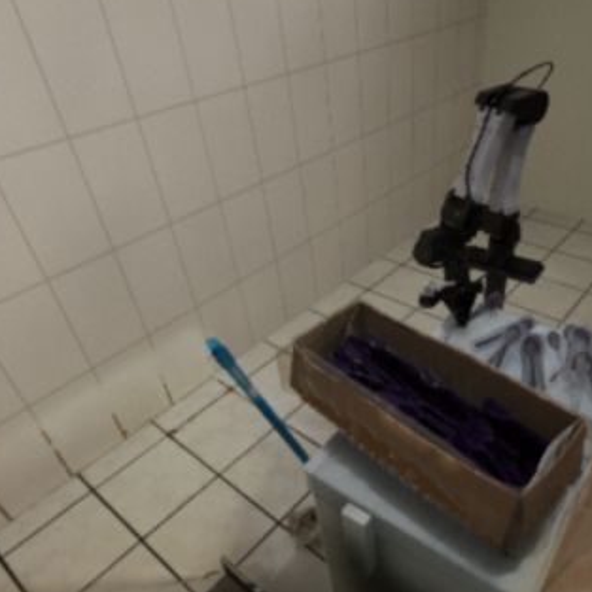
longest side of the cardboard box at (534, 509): 52.5 cm
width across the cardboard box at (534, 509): 24.5 cm
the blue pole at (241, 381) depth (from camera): 88.5 cm
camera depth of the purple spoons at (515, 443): 86.8 cm
